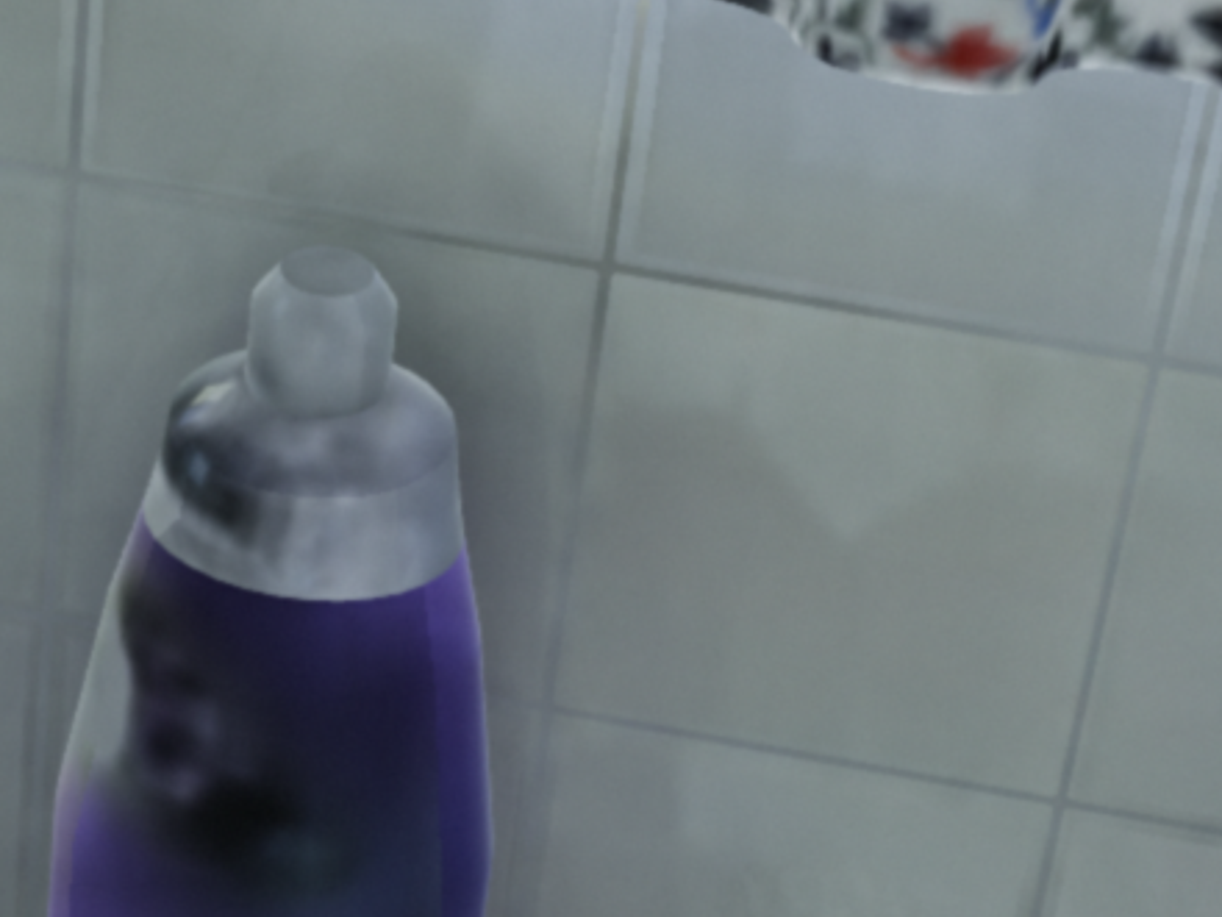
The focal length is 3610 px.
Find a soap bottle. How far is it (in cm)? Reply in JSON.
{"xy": [340, 862], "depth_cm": 71.5}
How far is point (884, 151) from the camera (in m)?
0.708
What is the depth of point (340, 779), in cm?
70.7
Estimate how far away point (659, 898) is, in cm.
79.6
